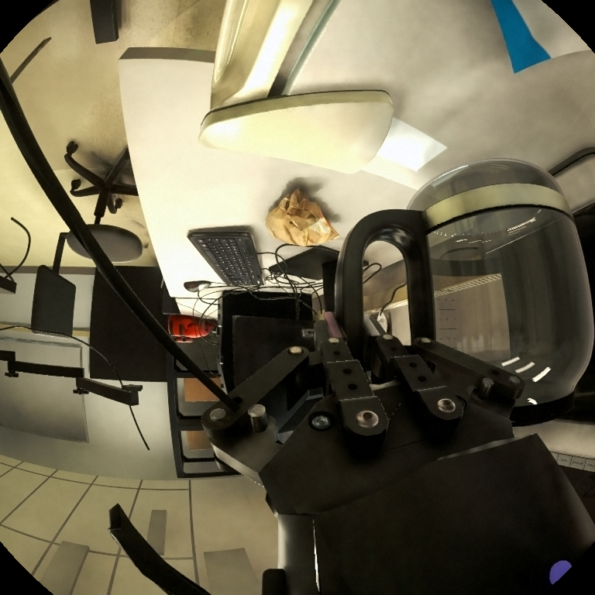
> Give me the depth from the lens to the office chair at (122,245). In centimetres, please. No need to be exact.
107 cm.
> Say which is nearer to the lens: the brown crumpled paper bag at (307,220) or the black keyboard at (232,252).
The brown crumpled paper bag.
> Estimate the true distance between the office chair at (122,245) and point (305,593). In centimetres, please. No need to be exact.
138 cm.
